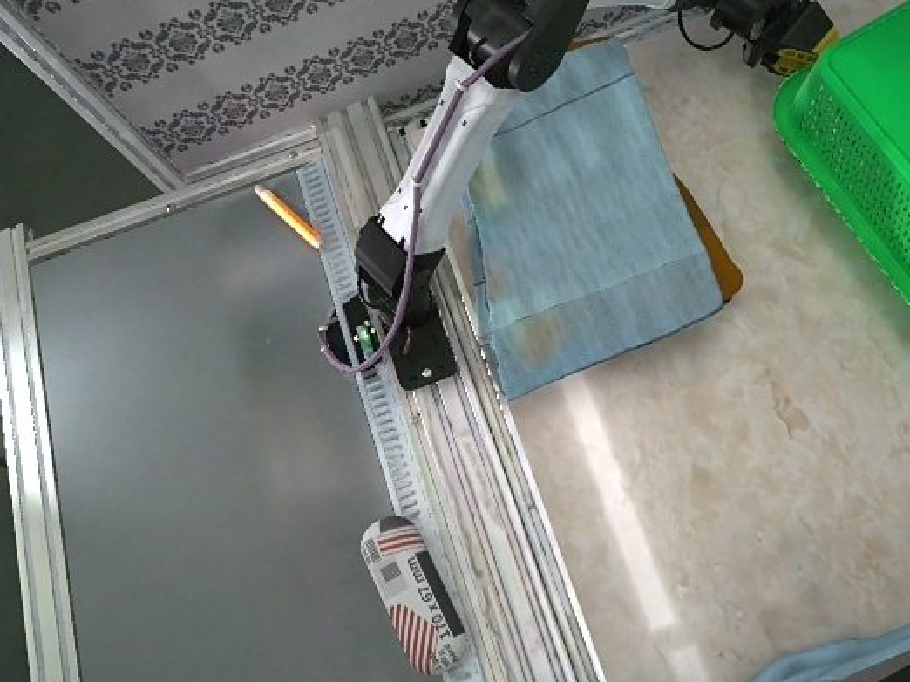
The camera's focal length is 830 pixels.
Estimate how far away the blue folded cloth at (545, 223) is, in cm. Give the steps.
Real span ≈ 23.7 cm
Opposite edges: (469, 254), (672, 172)
Span in the image = √((672 - 469)² + (254 - 172)²) = 219 px
Distance = focal length × real span / span in the image = 830 × 23.7 / 219 = 89.8 cm
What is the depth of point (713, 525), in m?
0.85
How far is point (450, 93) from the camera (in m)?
0.77
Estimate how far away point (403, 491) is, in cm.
93.0
